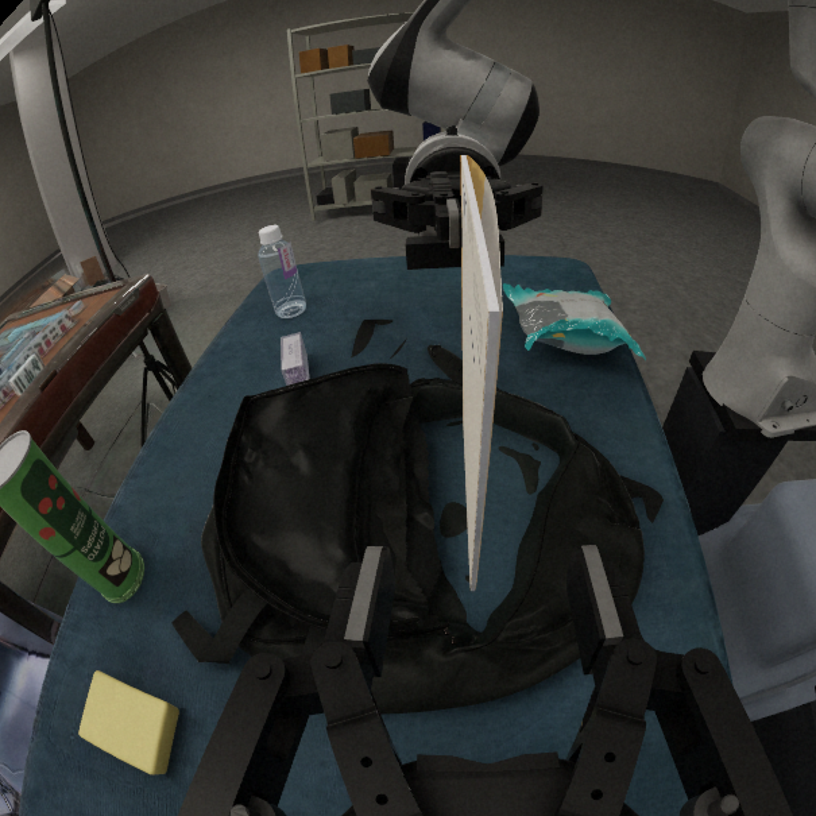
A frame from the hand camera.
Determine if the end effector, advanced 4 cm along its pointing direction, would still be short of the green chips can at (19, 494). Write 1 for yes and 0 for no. 1
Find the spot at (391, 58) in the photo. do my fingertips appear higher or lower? lower
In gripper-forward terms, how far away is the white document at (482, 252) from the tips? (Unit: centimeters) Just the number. 3.5
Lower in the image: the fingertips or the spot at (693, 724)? the spot at (693, 724)
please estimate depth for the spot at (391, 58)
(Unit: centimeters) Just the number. 28.9
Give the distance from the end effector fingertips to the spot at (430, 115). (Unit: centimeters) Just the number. 42.6
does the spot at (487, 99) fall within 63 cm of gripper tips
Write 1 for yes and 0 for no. 1
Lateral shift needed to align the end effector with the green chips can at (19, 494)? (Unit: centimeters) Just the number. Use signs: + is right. -37.1
